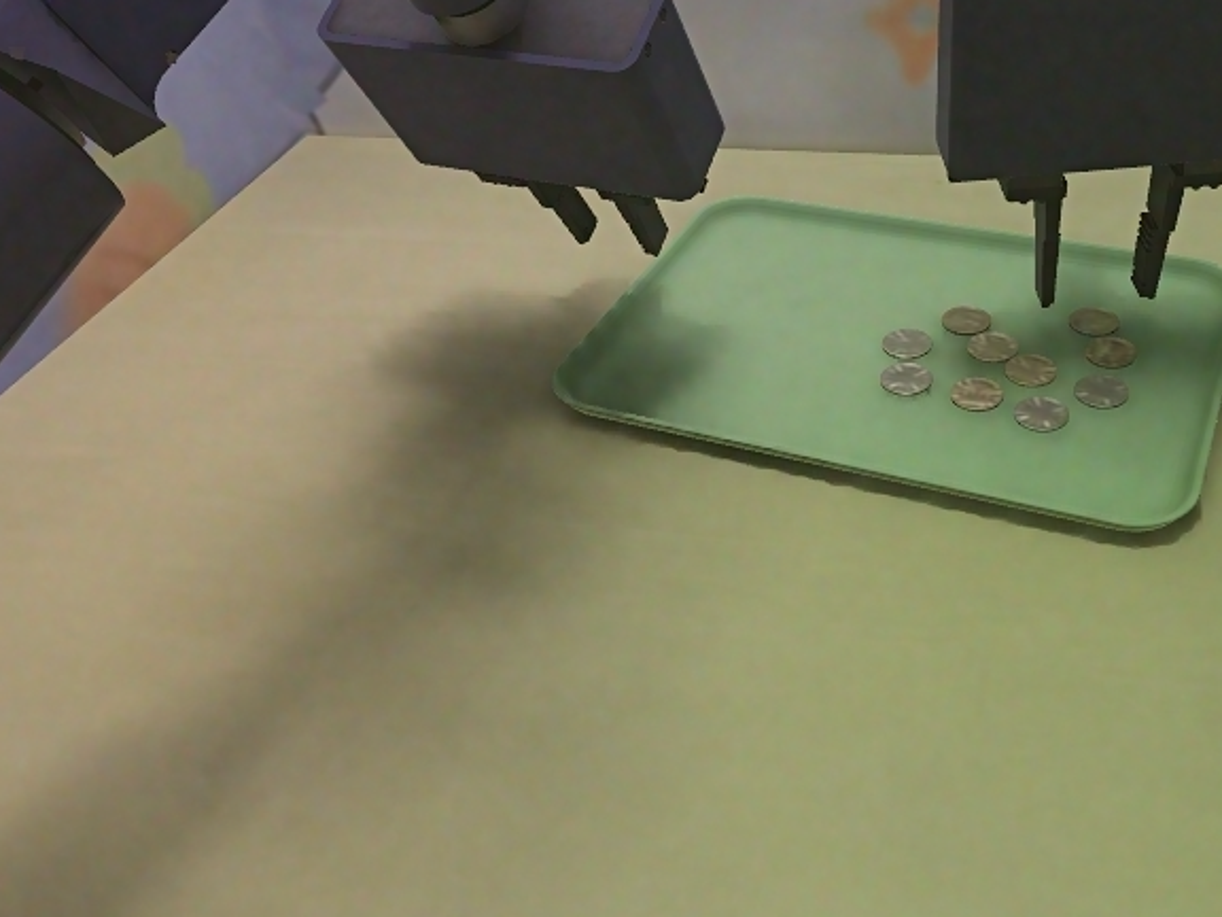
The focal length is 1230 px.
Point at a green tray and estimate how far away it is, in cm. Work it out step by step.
Position in the image: (705, 340)
Endpoints: (634, 280), (1219, 407)
Size in the image = √((1219 - 634)² + (407 - 280)²) = 599 px
Actual size ≈ 29.7 cm
Depth = focal length · actual size / size in the image = 1230 · 29.7 / 599 = 61.0 cm
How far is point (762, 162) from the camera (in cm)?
75.1
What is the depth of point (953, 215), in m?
0.686
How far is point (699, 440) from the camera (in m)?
0.547
